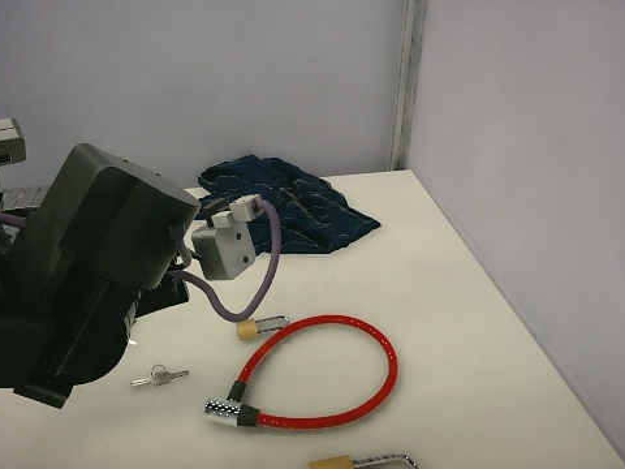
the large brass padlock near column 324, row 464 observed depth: 538 millimetres.
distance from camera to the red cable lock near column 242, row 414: 578 millimetres.
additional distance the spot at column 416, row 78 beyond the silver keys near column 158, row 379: 388 millimetres.
